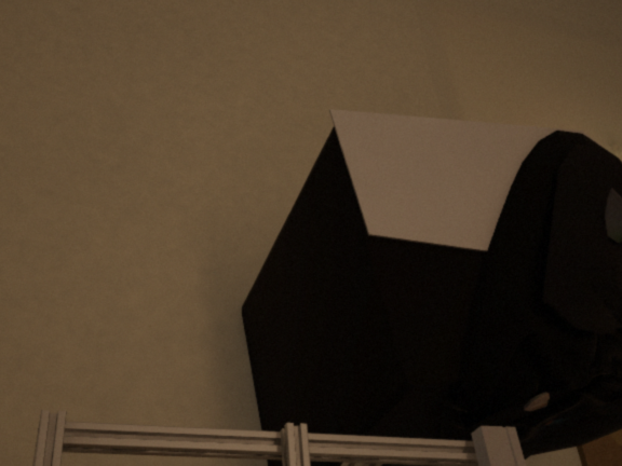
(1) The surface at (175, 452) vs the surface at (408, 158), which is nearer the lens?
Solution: the surface at (175, 452)
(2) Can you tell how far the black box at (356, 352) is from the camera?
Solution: approximately 953 mm
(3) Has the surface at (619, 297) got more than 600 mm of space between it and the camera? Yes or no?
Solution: yes
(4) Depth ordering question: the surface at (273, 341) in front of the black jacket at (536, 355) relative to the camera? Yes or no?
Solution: no
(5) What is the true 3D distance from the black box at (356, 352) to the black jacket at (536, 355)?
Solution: approximately 218 mm
